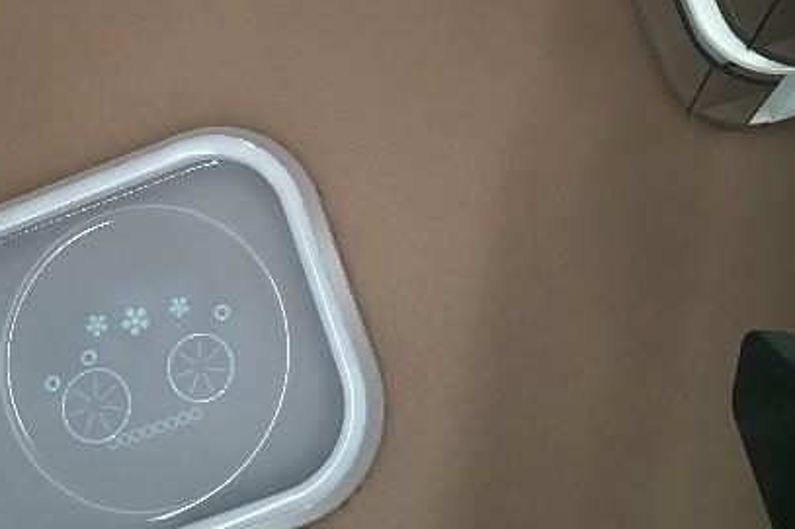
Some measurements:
> Which is nearer to the fingertips of the gripper, the spot at pixel [88, 36] or the spot at pixel [753, 264]?
spot at pixel [753, 264]
